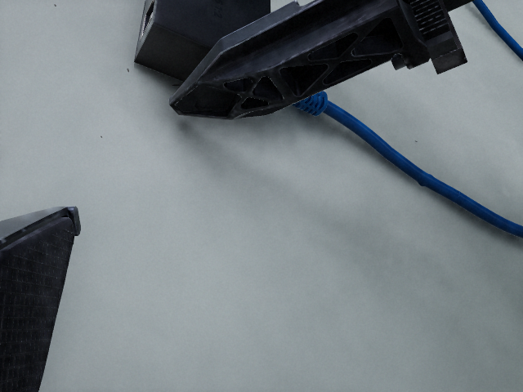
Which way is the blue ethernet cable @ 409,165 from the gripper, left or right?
right

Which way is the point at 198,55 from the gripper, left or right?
left

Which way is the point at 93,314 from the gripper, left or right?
left

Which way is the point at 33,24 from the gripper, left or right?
left

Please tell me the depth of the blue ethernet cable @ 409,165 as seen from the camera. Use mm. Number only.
243

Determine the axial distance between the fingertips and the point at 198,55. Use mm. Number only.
103

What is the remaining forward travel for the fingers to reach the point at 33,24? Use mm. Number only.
99

